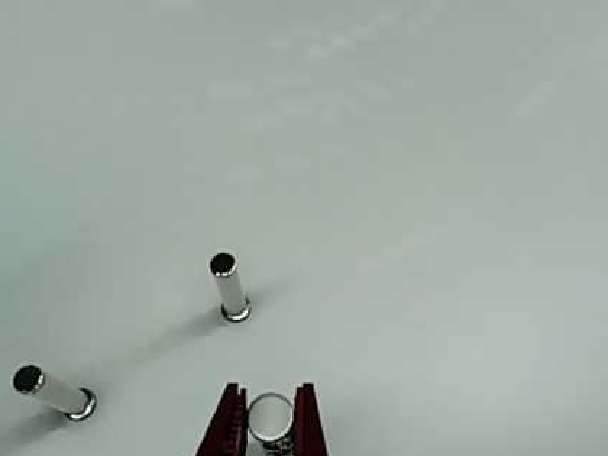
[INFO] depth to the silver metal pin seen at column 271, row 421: 7 in
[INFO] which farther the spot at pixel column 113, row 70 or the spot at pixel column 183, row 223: the spot at pixel column 113, row 70
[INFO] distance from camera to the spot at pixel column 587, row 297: 12 in
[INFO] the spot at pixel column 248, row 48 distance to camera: 15 in
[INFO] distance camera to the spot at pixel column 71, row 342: 11 in
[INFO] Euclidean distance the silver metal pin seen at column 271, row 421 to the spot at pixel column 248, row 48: 11 in
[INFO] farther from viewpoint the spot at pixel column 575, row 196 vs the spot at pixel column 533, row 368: the spot at pixel column 575, row 196
